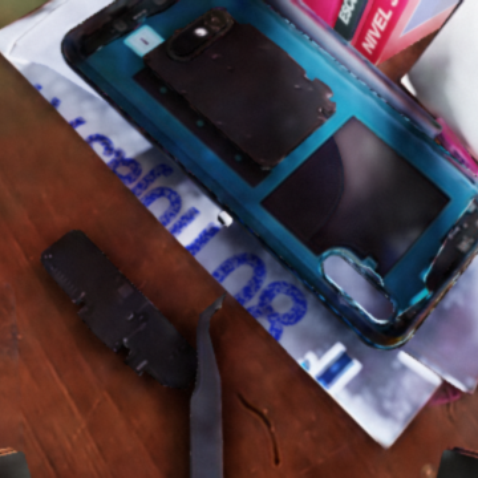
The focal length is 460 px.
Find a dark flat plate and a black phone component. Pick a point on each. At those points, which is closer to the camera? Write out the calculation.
Dark flat plate: at (238, 97), depth ≈ 17.2 cm
Black phone component: at (162, 355), depth ≈ 14.3 cm
Compare the depths: 14.3 < 17.2
Answer: black phone component
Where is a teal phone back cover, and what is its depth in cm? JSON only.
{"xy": [412, 203], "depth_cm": 16.9}
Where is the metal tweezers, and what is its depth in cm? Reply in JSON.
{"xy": [207, 380], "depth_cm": 13.8}
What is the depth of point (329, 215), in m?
0.164
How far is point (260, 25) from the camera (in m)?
0.188
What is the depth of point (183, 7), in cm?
18.7
